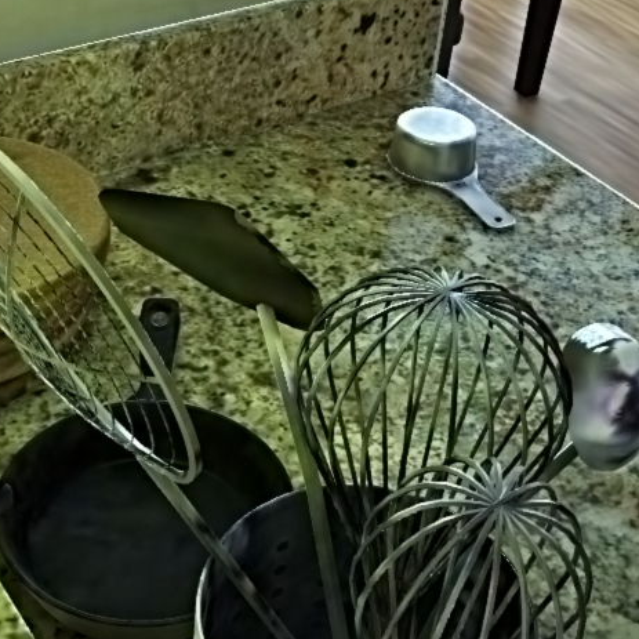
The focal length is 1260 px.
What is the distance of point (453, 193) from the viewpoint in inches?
38.21

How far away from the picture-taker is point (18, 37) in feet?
2.821

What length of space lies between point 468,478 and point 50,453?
1.341ft

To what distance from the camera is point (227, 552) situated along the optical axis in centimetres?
44.0

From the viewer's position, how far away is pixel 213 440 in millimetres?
714

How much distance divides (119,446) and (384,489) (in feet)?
0.917

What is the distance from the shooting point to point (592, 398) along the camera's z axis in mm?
472

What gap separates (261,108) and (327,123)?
0.063m

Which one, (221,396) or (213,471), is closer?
(213,471)

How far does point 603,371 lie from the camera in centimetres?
47.1

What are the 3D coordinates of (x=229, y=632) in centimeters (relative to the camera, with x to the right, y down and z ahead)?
(-3.5, 12.1, 49.5)

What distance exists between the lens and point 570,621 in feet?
1.162

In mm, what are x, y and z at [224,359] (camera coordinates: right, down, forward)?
(-60, 25, 800)

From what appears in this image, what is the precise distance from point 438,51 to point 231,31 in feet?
0.771

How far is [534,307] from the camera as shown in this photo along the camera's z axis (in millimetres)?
874

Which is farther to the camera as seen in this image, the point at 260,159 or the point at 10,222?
the point at 260,159

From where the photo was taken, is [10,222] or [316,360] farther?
[316,360]
